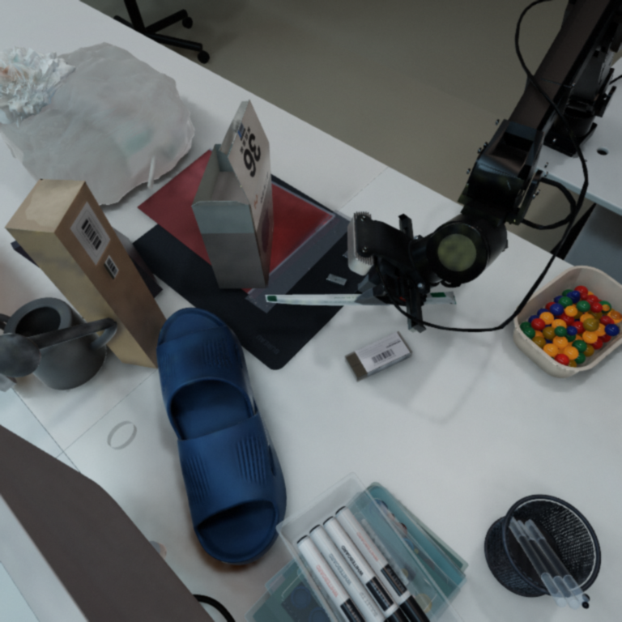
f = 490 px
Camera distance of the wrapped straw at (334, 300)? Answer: 66.7 cm.
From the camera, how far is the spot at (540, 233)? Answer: 176.1 cm.
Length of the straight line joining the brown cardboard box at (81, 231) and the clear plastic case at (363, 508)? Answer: 42.4 cm.
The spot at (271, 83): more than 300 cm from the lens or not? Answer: Nope.
